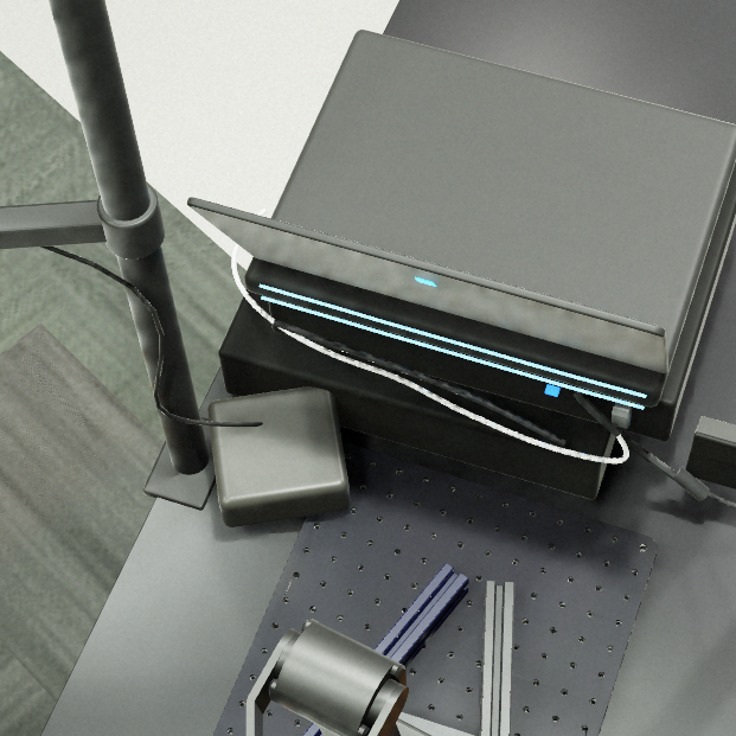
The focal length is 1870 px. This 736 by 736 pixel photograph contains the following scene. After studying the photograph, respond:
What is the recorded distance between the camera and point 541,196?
1654mm

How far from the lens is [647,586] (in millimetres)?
1649

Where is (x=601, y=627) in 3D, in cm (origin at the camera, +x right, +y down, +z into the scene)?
(20.2, 22.4, 161.6)

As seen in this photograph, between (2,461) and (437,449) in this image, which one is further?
(2,461)

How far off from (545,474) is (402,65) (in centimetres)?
40.1

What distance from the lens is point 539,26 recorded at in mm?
1985

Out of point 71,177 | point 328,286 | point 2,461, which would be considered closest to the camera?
point 328,286

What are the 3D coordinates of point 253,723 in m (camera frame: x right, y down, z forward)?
(-0.070, 0.218, 1.147)

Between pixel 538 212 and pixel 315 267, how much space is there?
21.8cm

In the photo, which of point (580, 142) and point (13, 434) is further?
point (13, 434)

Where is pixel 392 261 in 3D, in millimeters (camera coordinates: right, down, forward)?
(18, -78, 1373)

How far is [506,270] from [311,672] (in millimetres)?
563

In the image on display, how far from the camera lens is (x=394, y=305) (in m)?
1.60

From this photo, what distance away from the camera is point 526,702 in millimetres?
1582

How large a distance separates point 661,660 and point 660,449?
0.21 metres

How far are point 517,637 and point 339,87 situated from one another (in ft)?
1.73

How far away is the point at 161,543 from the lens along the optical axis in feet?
5.53

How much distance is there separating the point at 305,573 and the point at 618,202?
16.83 inches

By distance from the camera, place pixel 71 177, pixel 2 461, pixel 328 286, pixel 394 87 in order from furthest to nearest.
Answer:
pixel 71 177, pixel 2 461, pixel 394 87, pixel 328 286

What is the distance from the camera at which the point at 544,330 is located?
1.51 metres

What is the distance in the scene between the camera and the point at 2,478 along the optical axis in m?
2.65

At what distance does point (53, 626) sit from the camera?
253.5 cm

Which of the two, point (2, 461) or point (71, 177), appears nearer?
point (2, 461)
